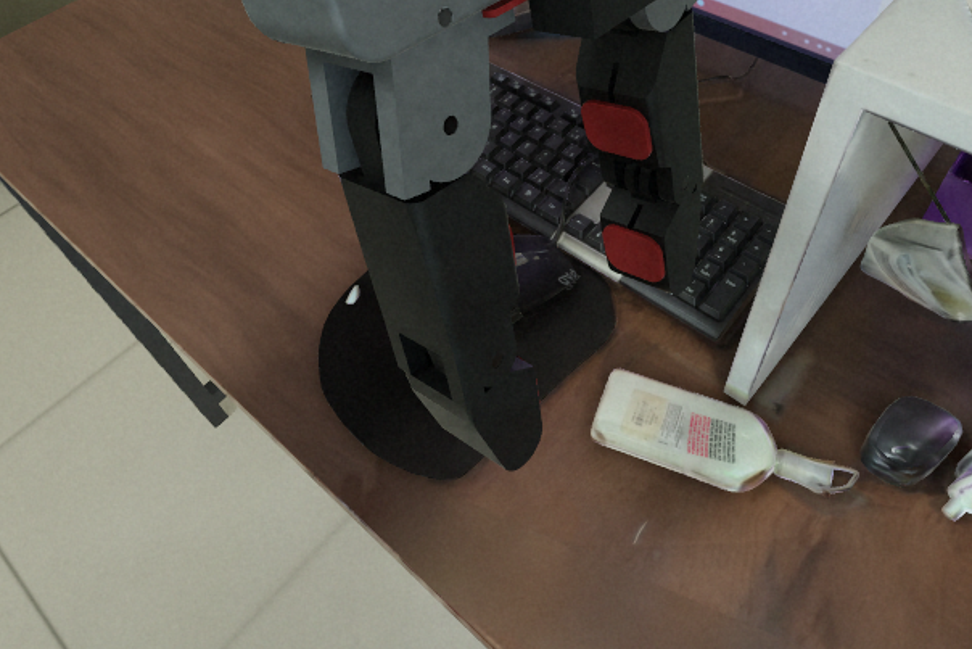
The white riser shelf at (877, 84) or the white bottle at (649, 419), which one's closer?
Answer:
The white riser shelf.
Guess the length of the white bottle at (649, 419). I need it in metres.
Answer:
Approximately 0.107 m.
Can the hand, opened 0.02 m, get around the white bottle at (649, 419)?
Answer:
No.
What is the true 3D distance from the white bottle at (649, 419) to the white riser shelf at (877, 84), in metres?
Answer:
Approximately 0.246 m.
